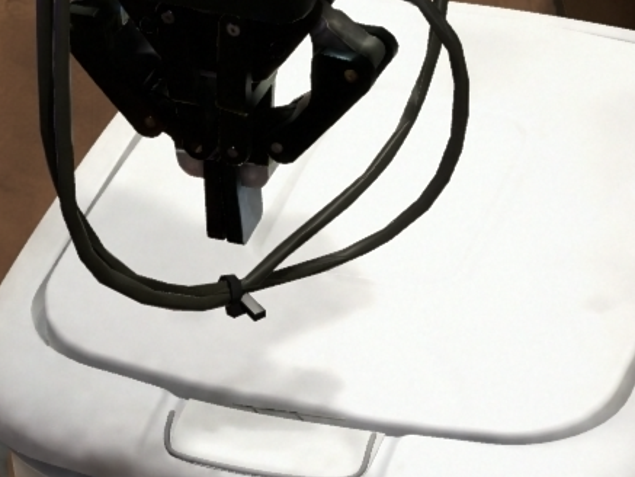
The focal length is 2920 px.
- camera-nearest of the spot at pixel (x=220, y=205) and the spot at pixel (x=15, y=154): The spot at pixel (x=220, y=205)
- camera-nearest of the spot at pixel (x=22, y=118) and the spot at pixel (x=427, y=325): The spot at pixel (x=427, y=325)
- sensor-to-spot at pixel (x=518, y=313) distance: 123cm
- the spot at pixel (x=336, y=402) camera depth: 120cm
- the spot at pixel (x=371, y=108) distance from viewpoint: 137cm
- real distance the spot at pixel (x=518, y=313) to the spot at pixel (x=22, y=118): 126cm
